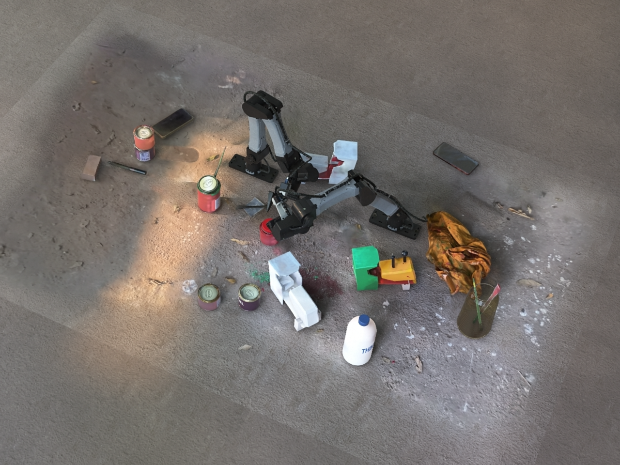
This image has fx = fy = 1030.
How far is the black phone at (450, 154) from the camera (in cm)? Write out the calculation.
Actual size ≈ 18.4 cm
Edge pixels: (437, 147), (474, 169)
Size in the image = sqrt((474 - 437)^2 + (169 - 147)^2) = 43 px
Depth = focal length * actual size / size in the image = 1030 * 18.4 / 43 = 440.7 cm
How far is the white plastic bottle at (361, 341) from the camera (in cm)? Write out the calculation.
Actual size ≈ 10.1 cm
Edge pixels: (345, 338), (373, 344)
Size in the image = sqrt((373 - 345)^2 + (344 - 338)^2) = 29 px
Depth = focal length * actual size / size in the image = 1030 * 10.1 / 29 = 358.7 cm
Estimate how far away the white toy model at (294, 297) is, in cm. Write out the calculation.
Actual size ≈ 27.3 cm
Edge pixels: (277, 256), (307, 326)
Size in the image = sqrt((307 - 277)^2 + (326 - 256)^2) = 76 px
Depth = focal length * actual size / size in the image = 1030 * 27.3 / 76 = 370.0 cm
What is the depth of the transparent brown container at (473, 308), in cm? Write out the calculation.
Actual size ≈ 11.7 cm
Edge pixels: (462, 305), (494, 316)
Size in the image = sqrt((494 - 462)^2 + (316 - 305)^2) = 34 px
Depth = focal length * actual size / size in the image = 1030 * 11.7 / 34 = 354.4 cm
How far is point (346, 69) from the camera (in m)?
4.556
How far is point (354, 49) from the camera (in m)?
4.640
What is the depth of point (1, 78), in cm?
438.7
